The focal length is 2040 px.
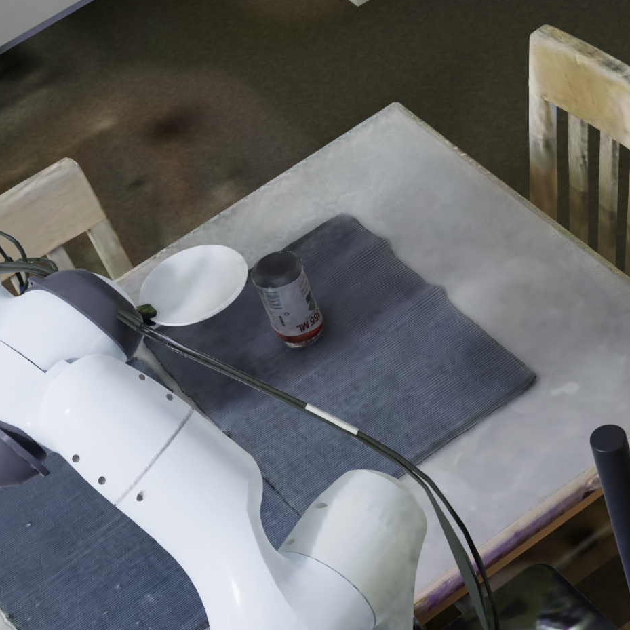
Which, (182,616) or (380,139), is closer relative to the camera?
(182,616)

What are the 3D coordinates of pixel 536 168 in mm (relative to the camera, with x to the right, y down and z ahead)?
(306, -202, 2809)

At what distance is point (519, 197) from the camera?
268.0cm

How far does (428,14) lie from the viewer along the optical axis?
4.276 meters

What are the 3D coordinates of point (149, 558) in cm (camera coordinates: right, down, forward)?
(-19.5, 28.6, 241.1)

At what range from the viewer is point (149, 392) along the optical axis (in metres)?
1.785

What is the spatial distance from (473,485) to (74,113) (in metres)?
2.215

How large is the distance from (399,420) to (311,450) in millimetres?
111

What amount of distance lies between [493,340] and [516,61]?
1.685m

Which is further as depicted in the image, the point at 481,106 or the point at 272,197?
the point at 481,106

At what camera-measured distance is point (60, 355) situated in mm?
1841

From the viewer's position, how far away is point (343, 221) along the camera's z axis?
2.734m

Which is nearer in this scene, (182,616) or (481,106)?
(182,616)

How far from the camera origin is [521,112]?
3.976 metres

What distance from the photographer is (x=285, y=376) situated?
256.0 cm

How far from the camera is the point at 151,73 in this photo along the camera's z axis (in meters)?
4.393

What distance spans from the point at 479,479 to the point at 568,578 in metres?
0.380
